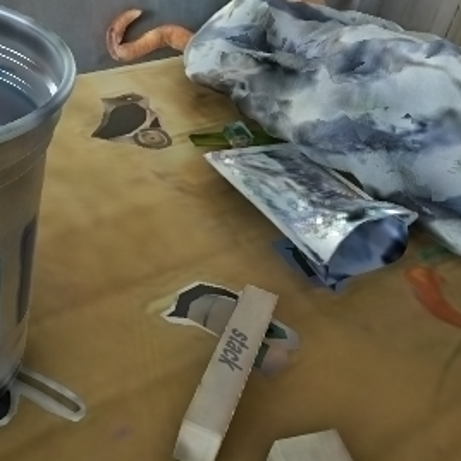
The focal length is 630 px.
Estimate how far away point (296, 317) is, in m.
0.286
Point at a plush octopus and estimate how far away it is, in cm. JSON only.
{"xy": [160, 35], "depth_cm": 121.1}
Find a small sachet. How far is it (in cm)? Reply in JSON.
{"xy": [350, 224], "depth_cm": 28.4}
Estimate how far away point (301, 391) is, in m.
0.254
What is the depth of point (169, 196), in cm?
34.4
